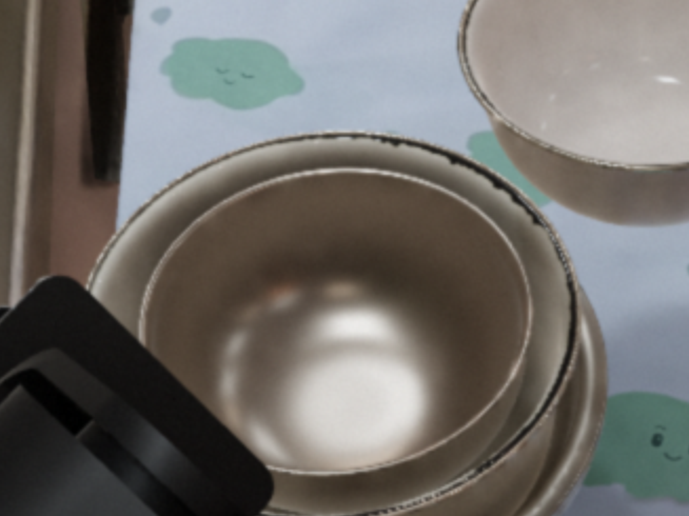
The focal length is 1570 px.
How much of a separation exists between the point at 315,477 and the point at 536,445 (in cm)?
7.2

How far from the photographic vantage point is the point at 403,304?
0.569m

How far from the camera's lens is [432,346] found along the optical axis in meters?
0.560

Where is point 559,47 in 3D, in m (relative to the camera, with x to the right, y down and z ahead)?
(0.067, -0.066, 0.491)

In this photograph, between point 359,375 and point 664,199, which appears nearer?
point 664,199

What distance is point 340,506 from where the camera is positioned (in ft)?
1.592

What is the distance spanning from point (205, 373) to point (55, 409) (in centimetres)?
29.1

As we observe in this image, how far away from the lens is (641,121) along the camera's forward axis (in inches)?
19.08

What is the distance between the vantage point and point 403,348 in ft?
1.849

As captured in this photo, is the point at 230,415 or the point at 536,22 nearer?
the point at 536,22

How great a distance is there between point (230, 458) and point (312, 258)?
0.845 feet

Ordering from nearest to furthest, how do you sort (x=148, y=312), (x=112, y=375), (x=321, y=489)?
(x=112, y=375)
(x=321, y=489)
(x=148, y=312)

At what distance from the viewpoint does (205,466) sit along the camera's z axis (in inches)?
12.49

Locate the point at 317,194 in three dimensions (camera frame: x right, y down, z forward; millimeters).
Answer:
(-10, -22, 558)

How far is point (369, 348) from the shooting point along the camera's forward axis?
56.6cm

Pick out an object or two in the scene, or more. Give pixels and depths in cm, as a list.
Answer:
- steel bowl (569,466): 49.1 cm
- small white enamel bowl (633,129): 48.3 cm

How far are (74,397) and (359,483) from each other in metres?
0.250

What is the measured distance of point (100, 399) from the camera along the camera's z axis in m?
0.228
